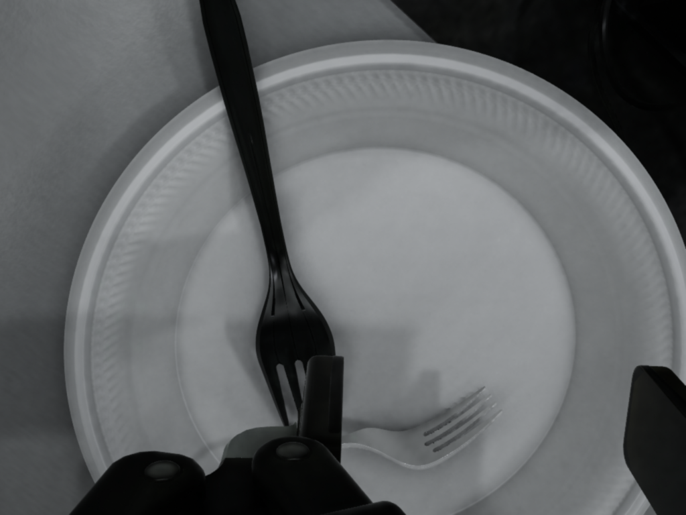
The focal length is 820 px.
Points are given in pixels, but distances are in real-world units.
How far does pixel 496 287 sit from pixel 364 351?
5.6cm

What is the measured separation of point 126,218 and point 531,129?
14.1 cm

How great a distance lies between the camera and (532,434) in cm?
32.4

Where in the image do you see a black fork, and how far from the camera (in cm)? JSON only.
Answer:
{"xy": [293, 328], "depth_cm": 28.6}

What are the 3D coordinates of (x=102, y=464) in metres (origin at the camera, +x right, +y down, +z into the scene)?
(-0.085, 0.073, 0.288)

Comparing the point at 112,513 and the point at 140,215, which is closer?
the point at 112,513

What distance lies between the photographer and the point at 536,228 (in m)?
0.307

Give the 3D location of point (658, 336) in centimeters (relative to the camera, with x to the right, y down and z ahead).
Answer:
(11.3, 2.8, 29.3)

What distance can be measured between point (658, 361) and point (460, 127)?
0.111 m

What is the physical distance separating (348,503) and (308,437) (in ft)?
0.078

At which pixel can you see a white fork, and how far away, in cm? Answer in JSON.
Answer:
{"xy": [415, 452], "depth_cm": 30.7}

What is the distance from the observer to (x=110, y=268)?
0.280 meters

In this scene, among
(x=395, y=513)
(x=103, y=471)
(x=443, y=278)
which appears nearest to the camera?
(x=395, y=513)

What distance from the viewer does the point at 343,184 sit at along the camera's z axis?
30.0 cm

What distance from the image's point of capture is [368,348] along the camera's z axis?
31.3 cm

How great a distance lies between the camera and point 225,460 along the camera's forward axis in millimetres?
130

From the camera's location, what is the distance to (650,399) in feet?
0.512

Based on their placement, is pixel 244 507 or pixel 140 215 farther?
pixel 140 215

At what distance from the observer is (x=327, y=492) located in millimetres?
111
